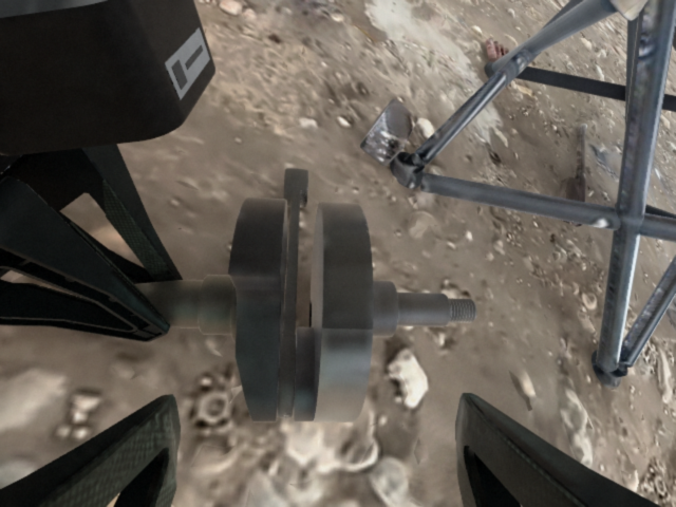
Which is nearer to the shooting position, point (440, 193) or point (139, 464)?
point (139, 464)

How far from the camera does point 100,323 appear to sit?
14.1 cm

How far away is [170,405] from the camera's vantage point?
0.088 meters

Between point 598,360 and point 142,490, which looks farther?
point 598,360

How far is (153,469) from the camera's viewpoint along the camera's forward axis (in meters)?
0.081

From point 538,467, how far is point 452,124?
0.288 m

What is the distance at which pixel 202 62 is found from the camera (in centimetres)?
8.6

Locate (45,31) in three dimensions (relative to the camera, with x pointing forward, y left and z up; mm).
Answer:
(57, 47, 36)

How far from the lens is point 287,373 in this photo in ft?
0.486

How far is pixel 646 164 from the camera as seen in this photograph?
21.8cm

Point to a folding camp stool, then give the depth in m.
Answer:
[649, 43], 0.188 m

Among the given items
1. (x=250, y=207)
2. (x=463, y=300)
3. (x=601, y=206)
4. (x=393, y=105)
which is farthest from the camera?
(x=393, y=105)

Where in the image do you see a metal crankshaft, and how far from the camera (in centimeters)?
(297, 379), 14.6 centimeters

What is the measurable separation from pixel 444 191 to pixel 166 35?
241 millimetres

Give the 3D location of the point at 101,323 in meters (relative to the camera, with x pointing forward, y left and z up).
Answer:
(0.141, 0.093, -0.028)

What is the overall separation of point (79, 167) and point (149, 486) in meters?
0.105

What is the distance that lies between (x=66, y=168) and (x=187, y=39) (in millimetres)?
79

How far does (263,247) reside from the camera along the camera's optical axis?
12.4cm

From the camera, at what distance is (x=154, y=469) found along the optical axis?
81mm
